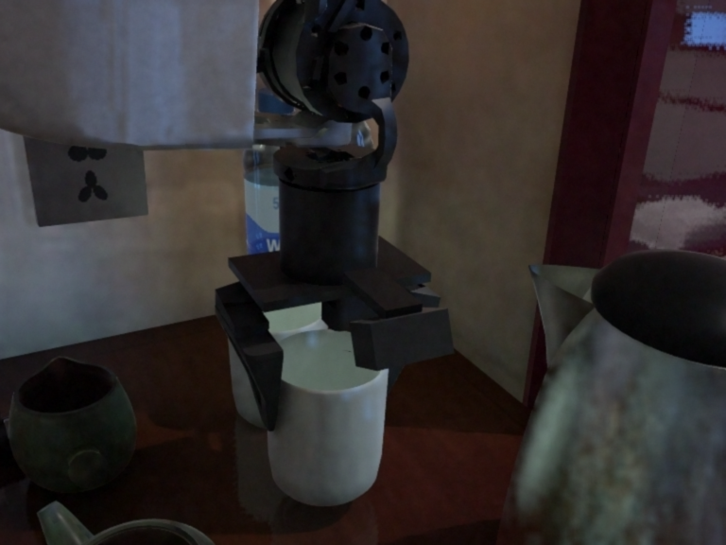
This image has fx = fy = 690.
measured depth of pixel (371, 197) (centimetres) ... 37.5
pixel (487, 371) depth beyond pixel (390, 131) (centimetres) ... 27.7
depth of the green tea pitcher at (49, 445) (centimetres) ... 44.1
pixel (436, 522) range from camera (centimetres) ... 45.4
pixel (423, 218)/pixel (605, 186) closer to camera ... pixel (605, 186)
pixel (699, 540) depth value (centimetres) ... 28.3
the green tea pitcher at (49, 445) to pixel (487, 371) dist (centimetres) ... 35.9
